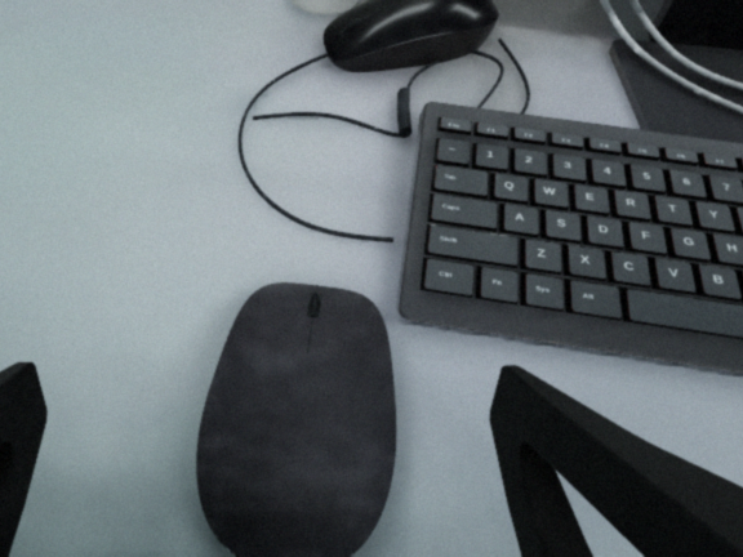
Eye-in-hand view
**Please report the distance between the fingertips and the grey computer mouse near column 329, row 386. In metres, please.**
around 0.08 metres

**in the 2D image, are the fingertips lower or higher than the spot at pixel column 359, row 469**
higher

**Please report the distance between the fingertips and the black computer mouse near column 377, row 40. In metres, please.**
around 0.29 metres

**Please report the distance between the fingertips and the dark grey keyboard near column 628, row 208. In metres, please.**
around 0.23 metres

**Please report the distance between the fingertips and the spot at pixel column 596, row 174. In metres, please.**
around 0.23 metres

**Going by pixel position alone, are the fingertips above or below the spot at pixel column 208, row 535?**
above

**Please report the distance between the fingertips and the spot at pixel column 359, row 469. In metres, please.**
around 0.08 metres

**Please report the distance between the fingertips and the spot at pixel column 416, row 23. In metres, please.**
around 0.30 metres

